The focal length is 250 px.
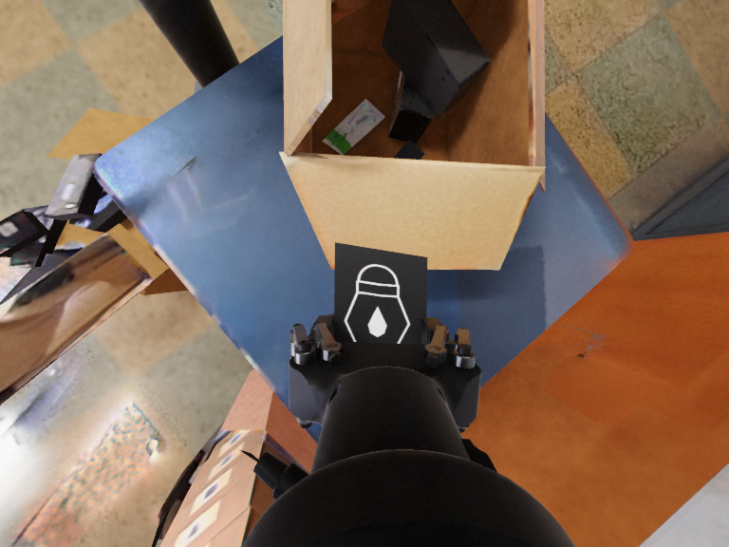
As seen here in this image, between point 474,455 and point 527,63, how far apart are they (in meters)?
0.495

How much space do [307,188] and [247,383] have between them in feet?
3.800

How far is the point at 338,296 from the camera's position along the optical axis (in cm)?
19.6

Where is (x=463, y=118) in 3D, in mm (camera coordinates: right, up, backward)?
(213, 333, -532)

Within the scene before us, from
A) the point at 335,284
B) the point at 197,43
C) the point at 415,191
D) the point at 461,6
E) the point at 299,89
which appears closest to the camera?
the point at 335,284

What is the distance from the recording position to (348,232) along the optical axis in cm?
33.2

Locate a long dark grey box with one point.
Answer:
(430, 28)

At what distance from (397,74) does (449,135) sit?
192 mm

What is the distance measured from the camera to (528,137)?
0.353 metres

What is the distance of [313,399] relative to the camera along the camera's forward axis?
0.106 metres

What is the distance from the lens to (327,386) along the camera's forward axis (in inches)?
4.06

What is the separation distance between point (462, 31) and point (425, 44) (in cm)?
6.5

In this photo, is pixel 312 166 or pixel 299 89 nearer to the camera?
pixel 299 89

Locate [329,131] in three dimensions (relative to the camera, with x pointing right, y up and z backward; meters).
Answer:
(-0.081, 0.333, -0.581)

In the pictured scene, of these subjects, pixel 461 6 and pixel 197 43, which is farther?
pixel 197 43

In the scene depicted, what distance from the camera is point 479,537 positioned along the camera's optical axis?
33mm

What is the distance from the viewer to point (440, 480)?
0.128 ft

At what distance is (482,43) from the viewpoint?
0.458 meters
